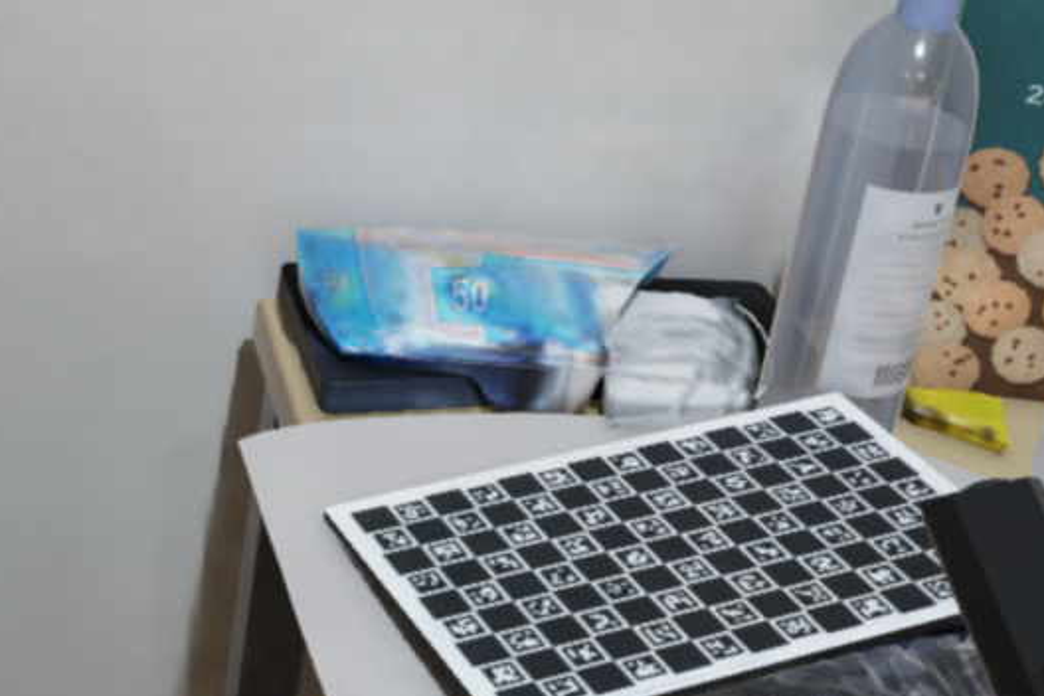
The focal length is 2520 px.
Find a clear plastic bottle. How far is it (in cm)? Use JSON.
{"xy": [851, 341], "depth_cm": 134.3}
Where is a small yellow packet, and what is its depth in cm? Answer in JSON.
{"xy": [957, 410], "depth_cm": 142.5}
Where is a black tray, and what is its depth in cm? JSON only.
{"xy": [343, 382], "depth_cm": 134.2}
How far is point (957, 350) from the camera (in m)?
1.47
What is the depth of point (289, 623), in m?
1.51
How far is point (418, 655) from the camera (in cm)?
115.9
